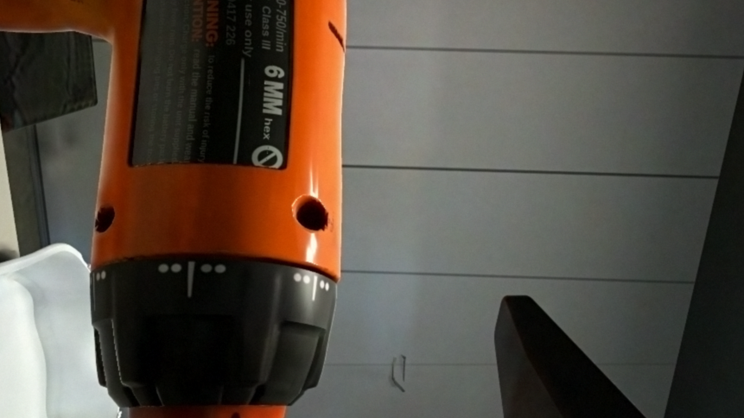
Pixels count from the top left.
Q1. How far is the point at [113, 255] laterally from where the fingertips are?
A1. left by 0.9 inches

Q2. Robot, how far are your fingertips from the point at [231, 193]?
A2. 0.9 inches

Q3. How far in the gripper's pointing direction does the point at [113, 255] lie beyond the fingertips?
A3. 0.6 inches

